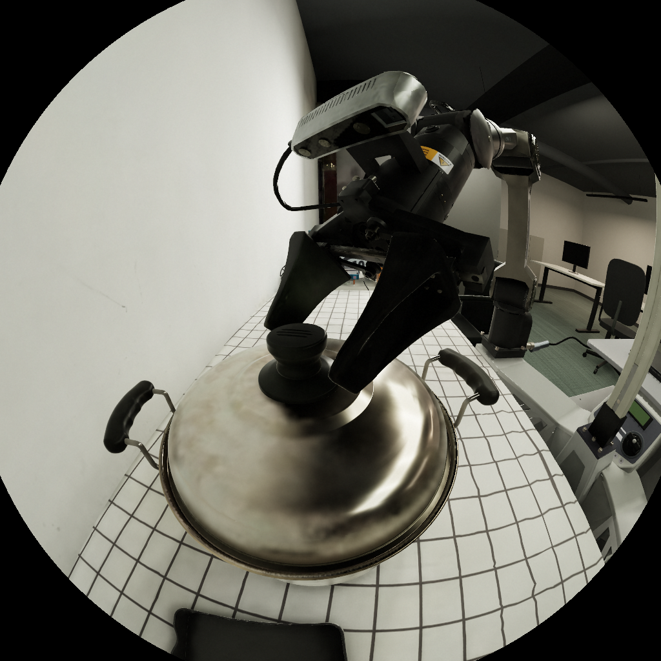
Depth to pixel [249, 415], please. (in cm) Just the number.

12.6

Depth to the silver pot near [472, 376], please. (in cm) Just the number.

17.7

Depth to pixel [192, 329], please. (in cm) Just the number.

42.5

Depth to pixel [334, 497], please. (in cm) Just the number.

9.1

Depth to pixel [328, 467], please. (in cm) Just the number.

10.2

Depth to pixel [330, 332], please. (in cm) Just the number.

61.9

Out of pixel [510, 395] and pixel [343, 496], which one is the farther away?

pixel [510, 395]

